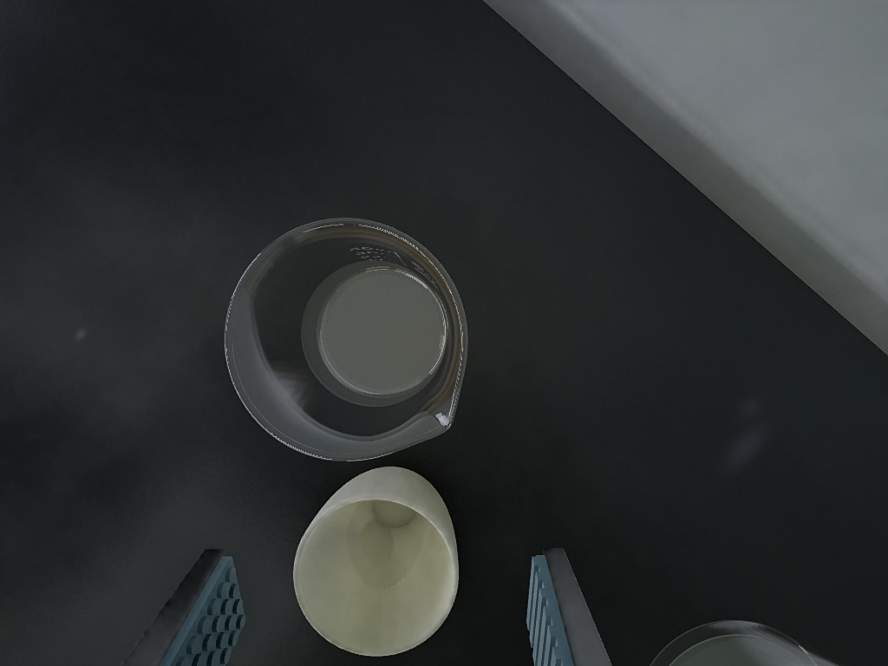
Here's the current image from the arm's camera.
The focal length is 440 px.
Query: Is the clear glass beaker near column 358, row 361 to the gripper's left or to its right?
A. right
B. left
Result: B. left
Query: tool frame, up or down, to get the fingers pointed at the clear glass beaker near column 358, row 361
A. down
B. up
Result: B. up
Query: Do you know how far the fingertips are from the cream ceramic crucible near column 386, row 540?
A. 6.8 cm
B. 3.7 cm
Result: B. 3.7 cm
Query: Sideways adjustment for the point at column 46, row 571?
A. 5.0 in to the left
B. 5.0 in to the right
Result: A. 5.0 in to the left
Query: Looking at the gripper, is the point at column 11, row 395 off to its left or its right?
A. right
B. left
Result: B. left
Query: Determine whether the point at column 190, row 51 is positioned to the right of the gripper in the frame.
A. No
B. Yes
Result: A. No
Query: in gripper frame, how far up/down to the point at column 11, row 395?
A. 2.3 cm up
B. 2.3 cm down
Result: A. 2.3 cm up
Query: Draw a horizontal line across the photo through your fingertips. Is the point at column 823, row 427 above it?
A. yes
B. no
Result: A. yes
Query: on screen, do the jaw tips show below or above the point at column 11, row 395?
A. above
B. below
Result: B. below
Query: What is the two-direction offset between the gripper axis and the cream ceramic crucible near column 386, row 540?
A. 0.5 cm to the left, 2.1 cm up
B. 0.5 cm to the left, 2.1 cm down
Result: B. 0.5 cm to the left, 2.1 cm down
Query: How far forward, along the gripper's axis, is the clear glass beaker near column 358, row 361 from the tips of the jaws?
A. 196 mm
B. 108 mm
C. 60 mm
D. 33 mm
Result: D. 33 mm
